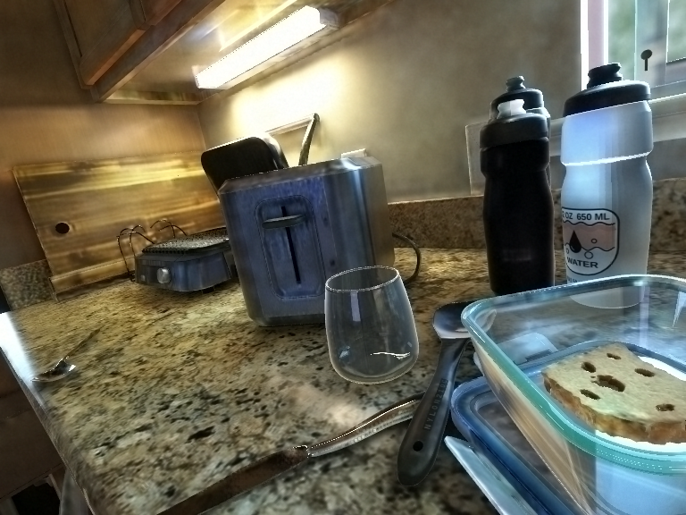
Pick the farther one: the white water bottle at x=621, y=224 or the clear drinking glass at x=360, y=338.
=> The white water bottle
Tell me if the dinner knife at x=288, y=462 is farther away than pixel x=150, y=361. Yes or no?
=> No
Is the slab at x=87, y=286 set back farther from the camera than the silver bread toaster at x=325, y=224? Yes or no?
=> Yes
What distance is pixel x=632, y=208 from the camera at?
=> About 337 mm
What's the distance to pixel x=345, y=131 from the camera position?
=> About 824 mm
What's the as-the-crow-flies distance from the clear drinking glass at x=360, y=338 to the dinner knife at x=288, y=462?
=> About 102 mm
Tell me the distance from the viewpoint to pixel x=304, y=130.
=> About 905 mm
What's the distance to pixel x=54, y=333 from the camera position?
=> About 623 mm
